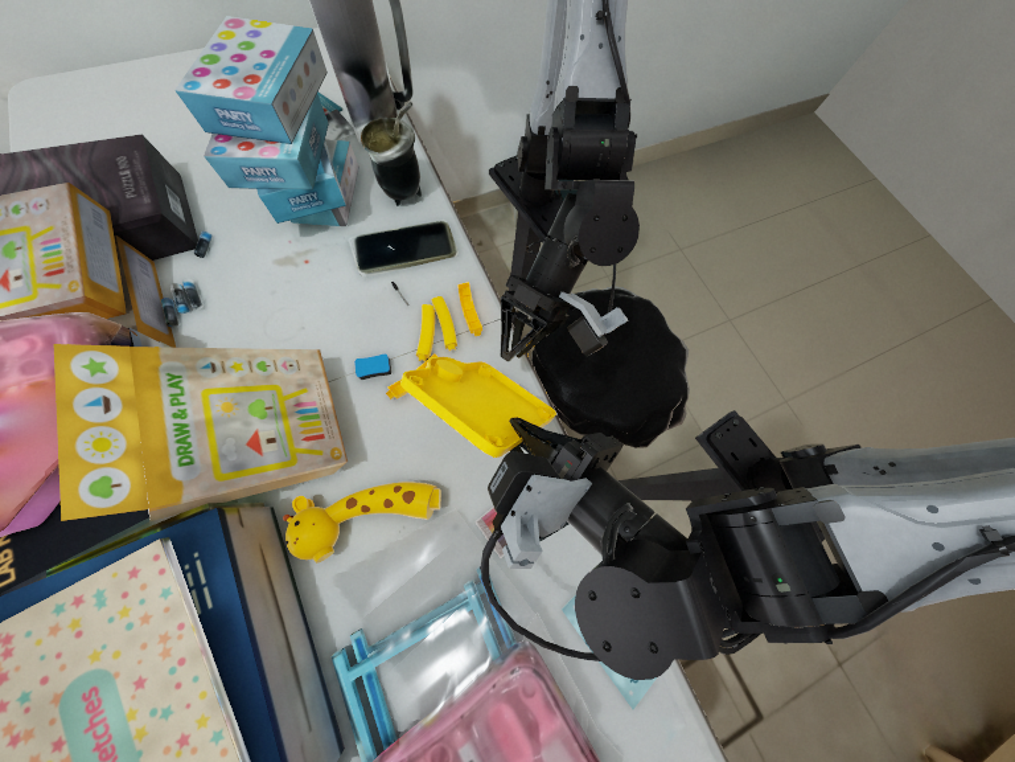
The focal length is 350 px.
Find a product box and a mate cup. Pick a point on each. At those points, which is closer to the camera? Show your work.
Product box: at (146, 451), depth ≈ 33.8 cm
Mate cup: at (389, 171), depth ≈ 57.0 cm
Compare the depths: 33.8 < 57.0
Closer: product box
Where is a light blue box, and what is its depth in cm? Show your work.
Location: (294, 172)
Edge pixels: (220, 177), (325, 139)
Size in the image = √((325 - 220)² + (177 - 139)²) = 112 px
True size ≈ 15.7 cm
Distance = focal length · true size / size in the image = 350 · 15.7 / 112 = 49.1 cm
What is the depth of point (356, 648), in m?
0.421
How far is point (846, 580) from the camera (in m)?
0.211
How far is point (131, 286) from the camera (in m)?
0.501
